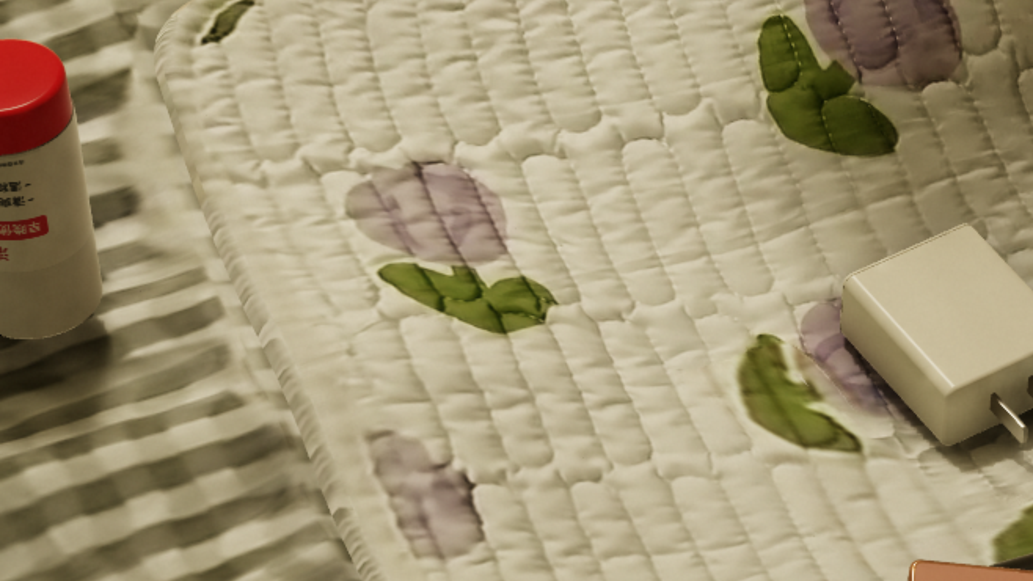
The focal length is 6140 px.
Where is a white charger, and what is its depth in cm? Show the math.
Position in the image: (923, 319)
Edge pixels: (888, 257), (1026, 409)
Size in pixels = √((1026 - 888)² + (409 - 257)²) = 205 px
Real size ≈ 5.8 cm
Distance from the camera = focal length × real size / size in pixels = 6140 × 5.8 / 205 = 173.7 cm
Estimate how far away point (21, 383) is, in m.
1.66
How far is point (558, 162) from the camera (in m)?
1.75
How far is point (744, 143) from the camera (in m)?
1.76
